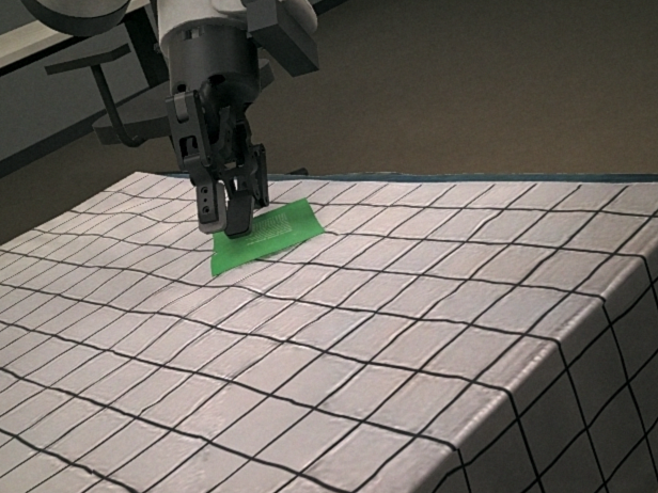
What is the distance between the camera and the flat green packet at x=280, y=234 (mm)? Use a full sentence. Relative to the camera, the flat green packet at x=280, y=234 sits at a depth of 805 millimeters.
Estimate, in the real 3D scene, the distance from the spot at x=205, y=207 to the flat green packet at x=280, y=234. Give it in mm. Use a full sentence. The 3D distance between the spot at x=205, y=207 and the flat green packet at x=280, y=234 comes to 65 millimeters.
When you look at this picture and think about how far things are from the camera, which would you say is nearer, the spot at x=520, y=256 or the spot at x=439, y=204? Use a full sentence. Comparing the spot at x=520, y=256 with the spot at x=439, y=204, the nearer to the camera is the spot at x=520, y=256.
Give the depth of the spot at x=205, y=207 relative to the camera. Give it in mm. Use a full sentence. The scene depth at the spot at x=205, y=207 is 780 millimeters.
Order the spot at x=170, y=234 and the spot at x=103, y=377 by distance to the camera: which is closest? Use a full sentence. Of the two, the spot at x=170, y=234 and the spot at x=103, y=377, the one nearest the camera is the spot at x=103, y=377.
